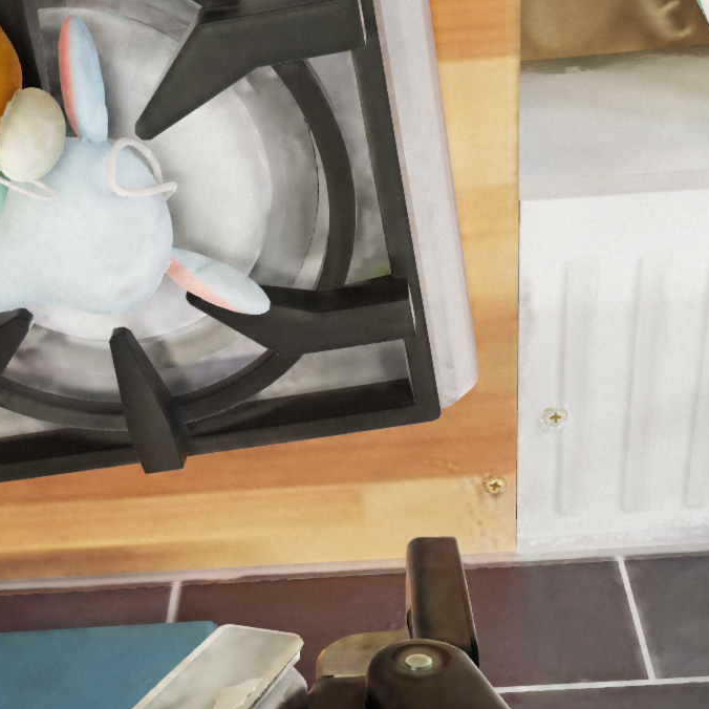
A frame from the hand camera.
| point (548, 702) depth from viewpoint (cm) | 29 |
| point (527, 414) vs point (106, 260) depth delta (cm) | 9 |
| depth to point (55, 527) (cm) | 33 |
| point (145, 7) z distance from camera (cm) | 23 |
